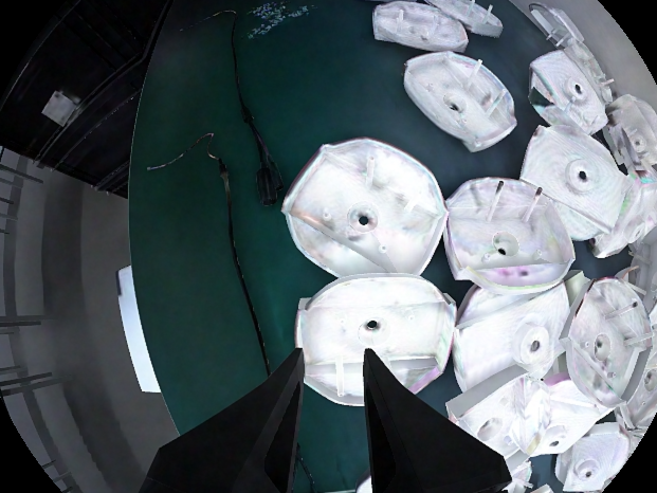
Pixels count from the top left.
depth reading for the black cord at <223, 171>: 21.0 centimetres
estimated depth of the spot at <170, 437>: 90.9 centimetres
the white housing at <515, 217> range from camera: 17.6 centimetres
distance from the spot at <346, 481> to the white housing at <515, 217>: 29.8 centimetres
